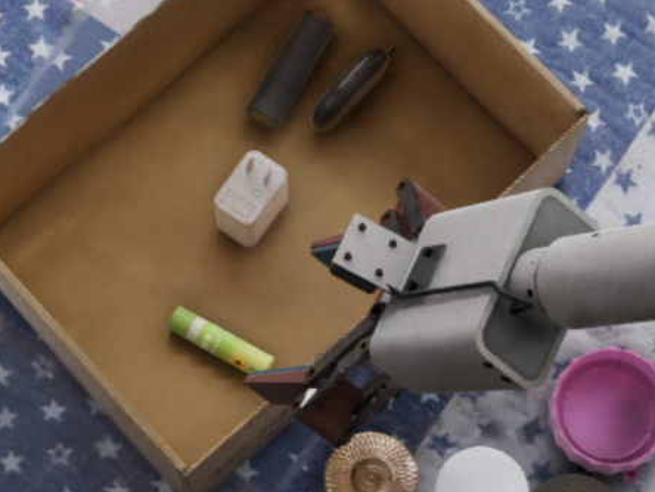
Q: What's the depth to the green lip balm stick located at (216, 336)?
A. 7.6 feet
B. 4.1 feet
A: B
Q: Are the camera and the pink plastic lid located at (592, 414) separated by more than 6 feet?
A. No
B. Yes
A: A
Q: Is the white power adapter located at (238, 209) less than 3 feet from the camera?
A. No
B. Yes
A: A
